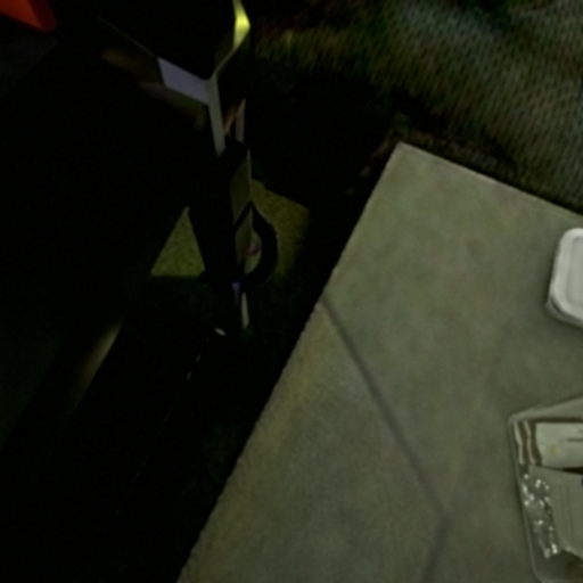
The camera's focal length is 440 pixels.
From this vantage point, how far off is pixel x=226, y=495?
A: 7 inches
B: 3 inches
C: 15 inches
C
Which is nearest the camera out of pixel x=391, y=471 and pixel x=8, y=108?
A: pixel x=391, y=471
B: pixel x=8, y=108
B
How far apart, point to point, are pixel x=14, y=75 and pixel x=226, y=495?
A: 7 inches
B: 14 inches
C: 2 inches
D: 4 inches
B
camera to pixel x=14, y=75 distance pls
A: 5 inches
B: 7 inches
A
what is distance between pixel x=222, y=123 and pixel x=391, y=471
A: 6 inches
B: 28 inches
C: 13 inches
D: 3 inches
C
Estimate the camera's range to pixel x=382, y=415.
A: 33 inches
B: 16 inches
B
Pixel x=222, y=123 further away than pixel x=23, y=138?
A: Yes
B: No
A
